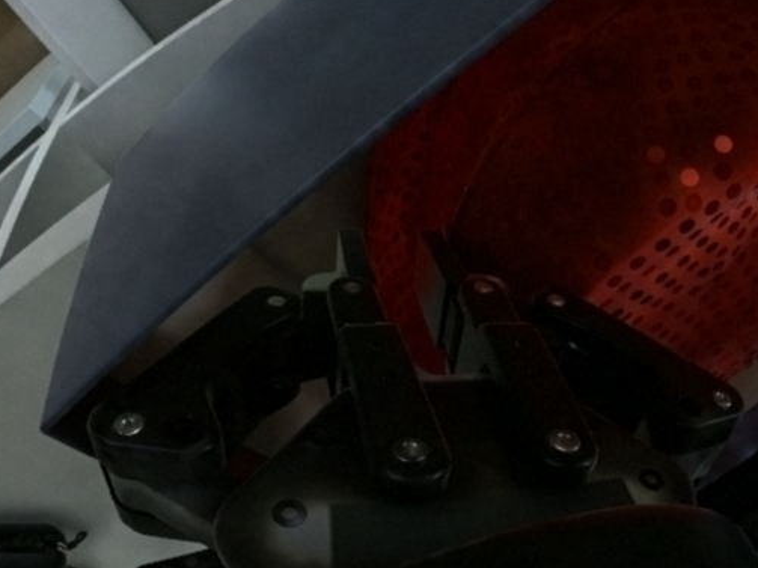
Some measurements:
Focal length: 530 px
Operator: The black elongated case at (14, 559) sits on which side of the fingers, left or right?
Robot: Left.
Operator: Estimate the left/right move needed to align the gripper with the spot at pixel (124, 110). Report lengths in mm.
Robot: Left 168 mm.
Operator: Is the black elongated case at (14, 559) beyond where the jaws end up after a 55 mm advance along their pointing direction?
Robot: No.
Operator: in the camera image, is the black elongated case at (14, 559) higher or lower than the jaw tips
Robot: Lower.
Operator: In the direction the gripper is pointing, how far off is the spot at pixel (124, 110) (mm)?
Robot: About 236 mm.
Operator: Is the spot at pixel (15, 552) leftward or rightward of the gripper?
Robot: Left.
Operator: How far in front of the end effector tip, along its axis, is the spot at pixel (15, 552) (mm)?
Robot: About 46 mm.
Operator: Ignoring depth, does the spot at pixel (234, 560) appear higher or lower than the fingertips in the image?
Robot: Lower.
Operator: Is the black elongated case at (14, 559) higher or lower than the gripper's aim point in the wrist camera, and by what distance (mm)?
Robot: Down 288 mm.
